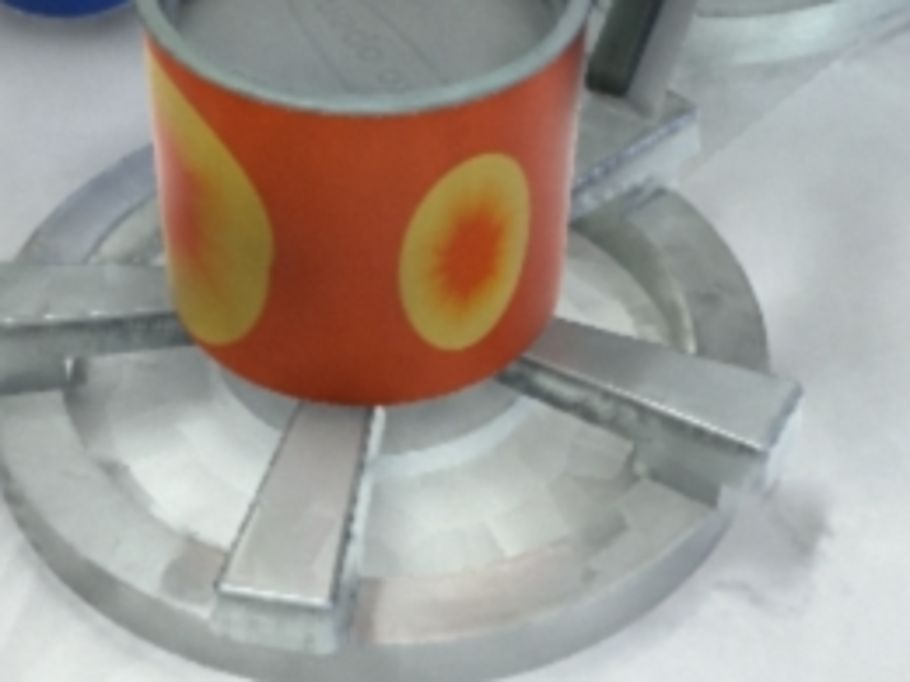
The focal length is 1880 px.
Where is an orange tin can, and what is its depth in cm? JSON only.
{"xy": [278, 288], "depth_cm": 26.8}
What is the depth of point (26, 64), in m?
0.384
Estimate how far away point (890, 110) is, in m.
0.380
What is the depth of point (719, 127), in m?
0.374
